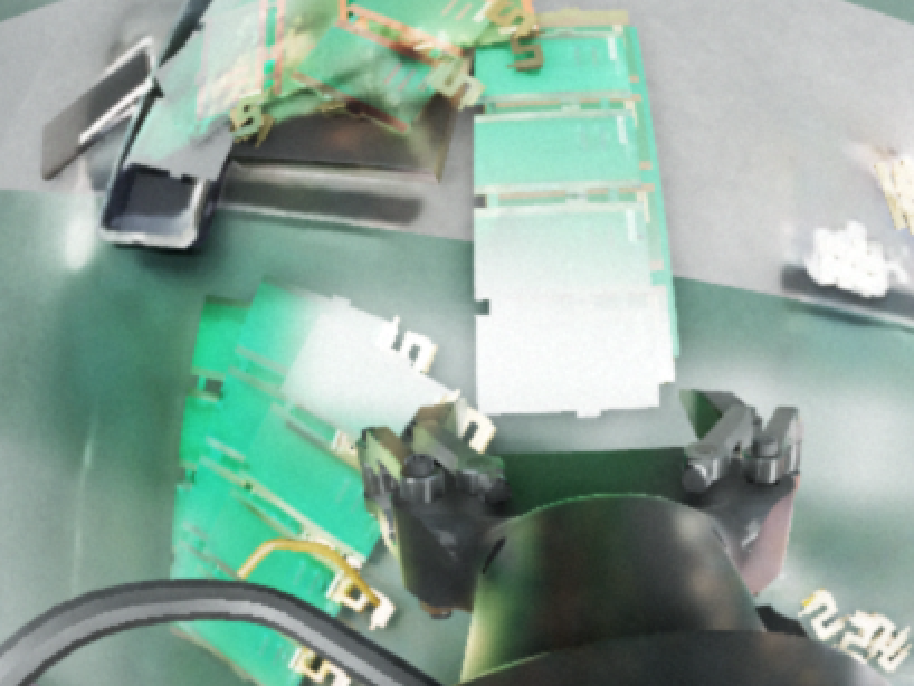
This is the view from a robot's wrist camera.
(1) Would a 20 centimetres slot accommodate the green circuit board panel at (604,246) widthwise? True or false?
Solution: true
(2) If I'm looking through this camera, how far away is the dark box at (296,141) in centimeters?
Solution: 26.3
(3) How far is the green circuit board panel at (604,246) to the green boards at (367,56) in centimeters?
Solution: 16.0
